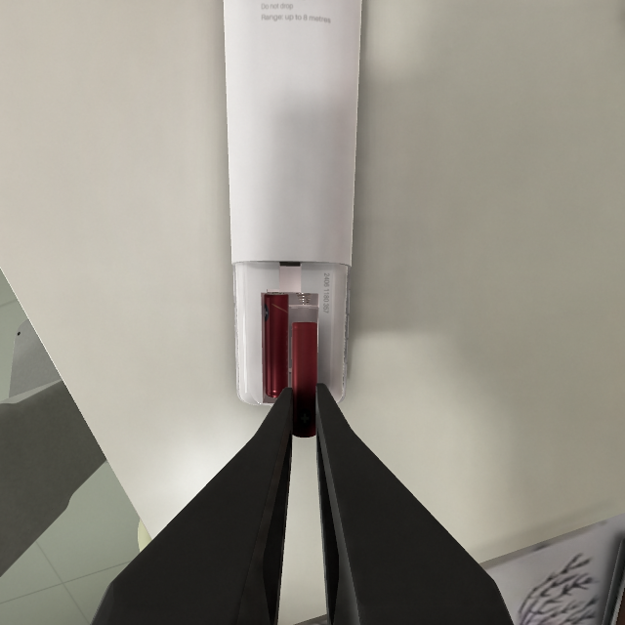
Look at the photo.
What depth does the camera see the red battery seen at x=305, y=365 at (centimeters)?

I'd say 11.3 cm.

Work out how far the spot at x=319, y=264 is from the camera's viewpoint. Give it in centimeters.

The camera is 11.5 cm from the spot at x=319, y=264.

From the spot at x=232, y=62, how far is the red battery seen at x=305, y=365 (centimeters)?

Close to 10.7 cm.

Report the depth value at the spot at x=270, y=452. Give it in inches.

It's roughly 2.8 in from the lens.

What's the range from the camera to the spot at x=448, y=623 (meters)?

I'd say 0.036 m.

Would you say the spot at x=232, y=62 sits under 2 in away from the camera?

no

